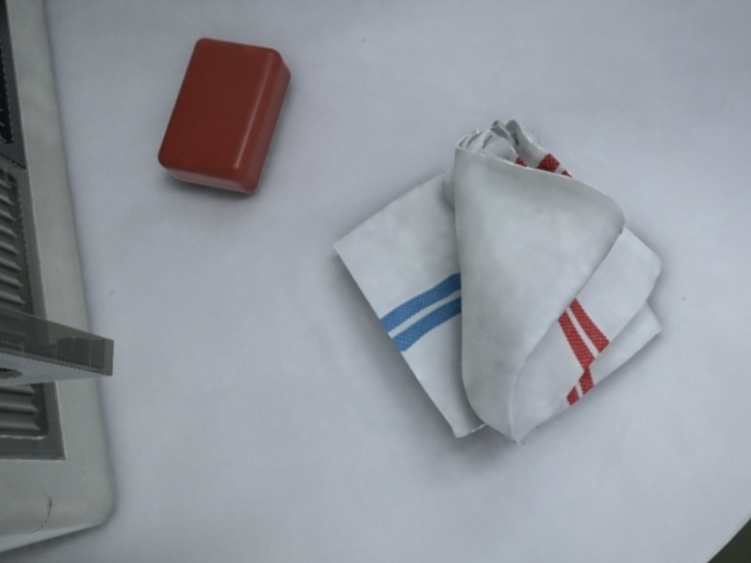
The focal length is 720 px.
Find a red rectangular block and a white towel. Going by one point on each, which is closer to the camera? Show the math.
Red rectangular block: pixel (227, 154), depth ≈ 48.1 cm
White towel: pixel (531, 311), depth ≈ 35.4 cm
Depths: 35.4 < 48.1
Closer: white towel
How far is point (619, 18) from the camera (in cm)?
51.7
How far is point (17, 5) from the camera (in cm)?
52.7
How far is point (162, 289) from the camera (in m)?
0.501
